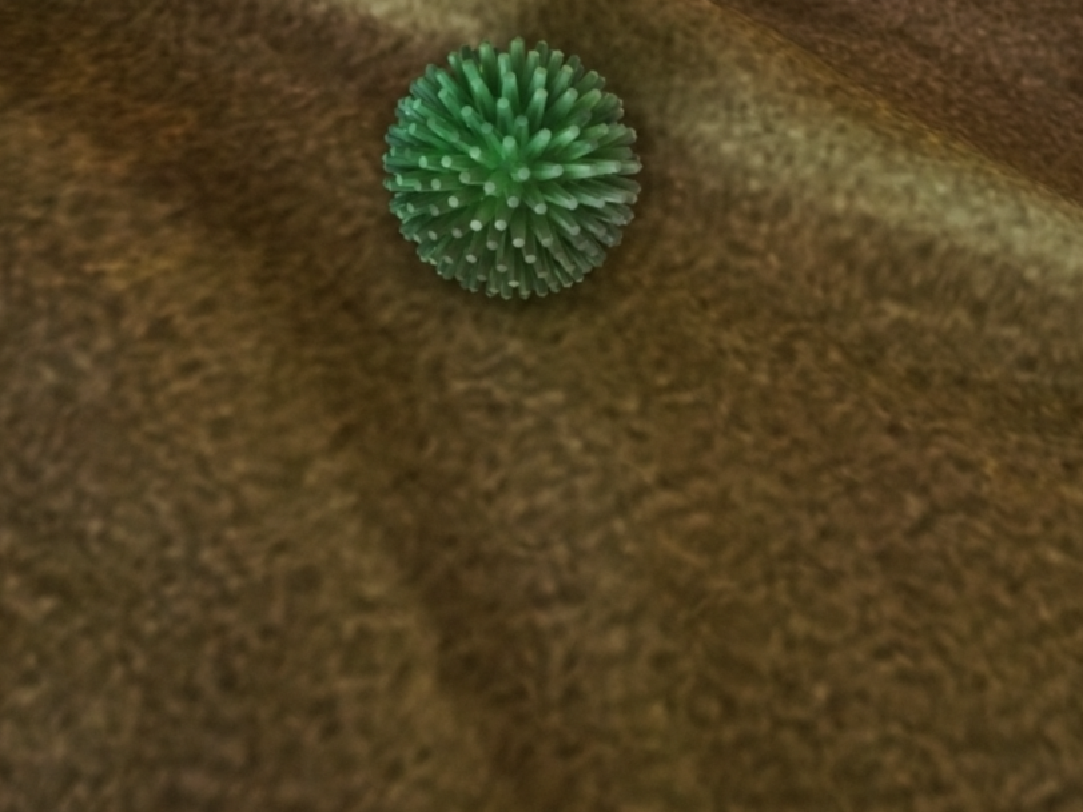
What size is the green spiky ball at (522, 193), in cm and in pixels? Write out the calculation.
Actual span ≈ 3.9 cm
Opposite edges: (459, 48), (563, 287)
Apparent span = √((563 - 459)² + (287 - 48)²) = 261 px
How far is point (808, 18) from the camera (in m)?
0.195
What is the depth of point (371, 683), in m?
0.113
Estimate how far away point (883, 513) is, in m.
0.139
